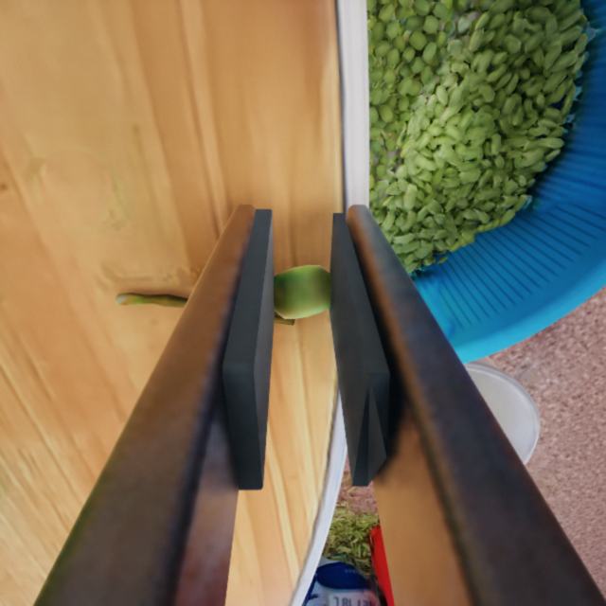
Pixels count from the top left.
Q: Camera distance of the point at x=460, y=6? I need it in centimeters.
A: 29.5 centimeters
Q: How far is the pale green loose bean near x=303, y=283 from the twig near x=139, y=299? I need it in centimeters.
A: 4.4 centimeters
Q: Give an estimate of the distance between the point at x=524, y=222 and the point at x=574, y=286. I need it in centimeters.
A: 8.4 centimeters
